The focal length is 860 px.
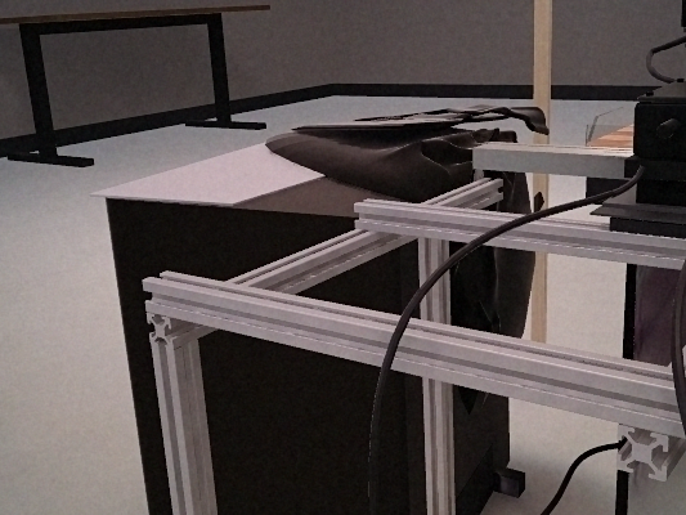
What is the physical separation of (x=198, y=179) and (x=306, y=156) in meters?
0.148

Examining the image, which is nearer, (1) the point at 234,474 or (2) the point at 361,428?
(2) the point at 361,428

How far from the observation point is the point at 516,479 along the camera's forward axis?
1.219 metres

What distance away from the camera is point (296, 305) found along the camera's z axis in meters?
0.449

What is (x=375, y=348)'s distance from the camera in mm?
412

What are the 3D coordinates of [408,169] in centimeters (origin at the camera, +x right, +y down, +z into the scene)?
(7.3, -9.8, 94.5)

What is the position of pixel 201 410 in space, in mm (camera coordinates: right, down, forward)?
(-86, 93, 522)

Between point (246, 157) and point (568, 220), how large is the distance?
0.737 metres

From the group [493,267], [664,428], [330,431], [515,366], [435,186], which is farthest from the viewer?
[493,267]

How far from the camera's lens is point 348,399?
3.067ft

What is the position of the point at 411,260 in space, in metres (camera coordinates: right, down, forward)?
(0.071, 0.003, 0.892)

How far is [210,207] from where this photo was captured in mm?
956

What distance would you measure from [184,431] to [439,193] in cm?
45.8

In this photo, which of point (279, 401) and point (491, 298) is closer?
point (279, 401)

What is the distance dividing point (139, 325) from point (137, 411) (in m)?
0.126

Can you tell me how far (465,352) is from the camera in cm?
37.5

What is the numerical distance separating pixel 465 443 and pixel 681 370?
833 millimetres

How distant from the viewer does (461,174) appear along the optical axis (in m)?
0.925

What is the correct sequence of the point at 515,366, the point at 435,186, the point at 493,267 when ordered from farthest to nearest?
the point at 493,267, the point at 435,186, the point at 515,366

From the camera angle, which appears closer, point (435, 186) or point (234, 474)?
point (435, 186)

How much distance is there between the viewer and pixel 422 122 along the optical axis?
996 millimetres

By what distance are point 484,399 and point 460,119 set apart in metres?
0.372

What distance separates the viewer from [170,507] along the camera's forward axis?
1.128 meters
